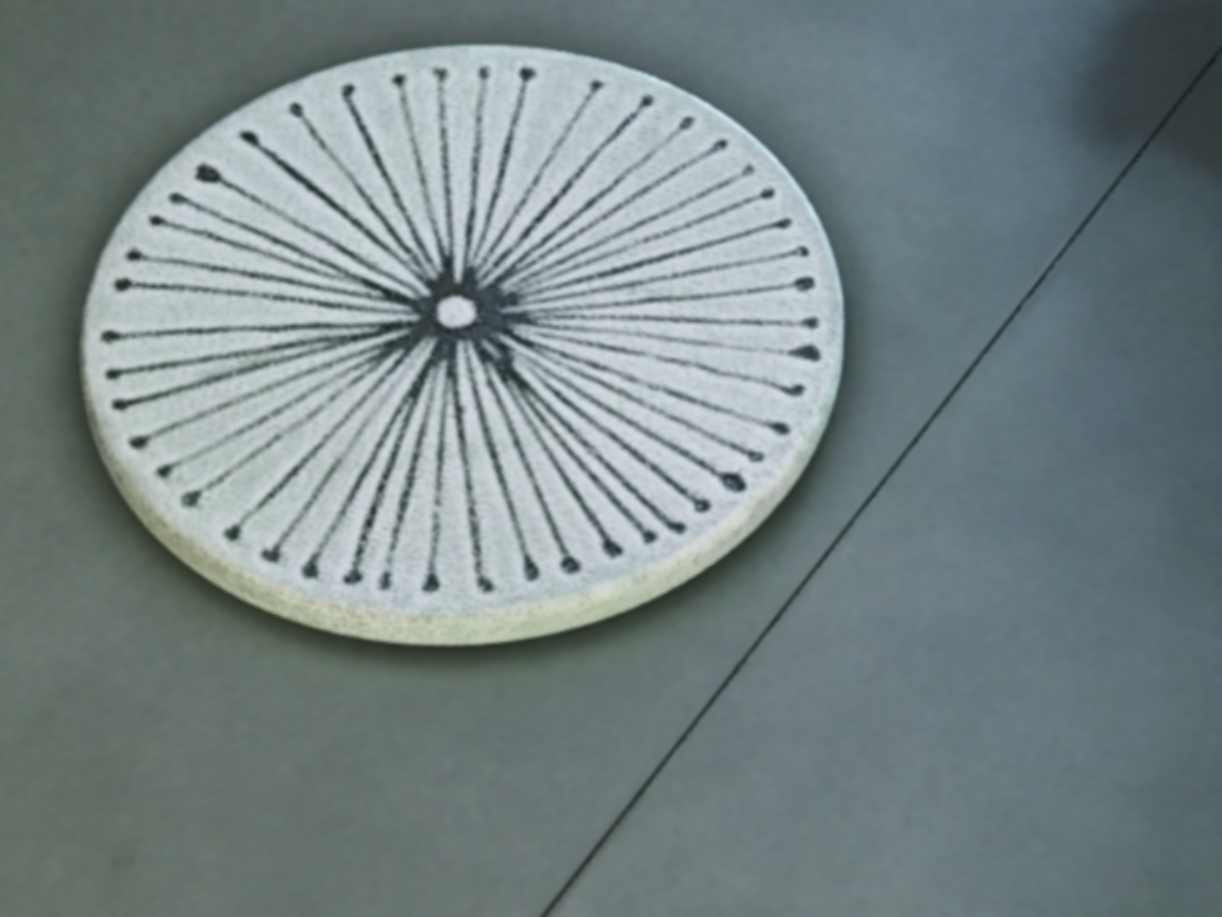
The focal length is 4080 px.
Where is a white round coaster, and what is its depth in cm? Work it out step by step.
Position in the image: (428, 231)
Endpoints: (80, 344), (843, 344)
Size in pixels = 843 - 80 = 763 px
Physical size ≈ 10.4 cm
Distance from the camera = focal length × physical size / size in pixels = 4080 × 10.4 / 763 = 55.6 cm
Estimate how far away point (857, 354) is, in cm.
55.7
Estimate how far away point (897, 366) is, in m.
0.555
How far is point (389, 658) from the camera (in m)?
0.532
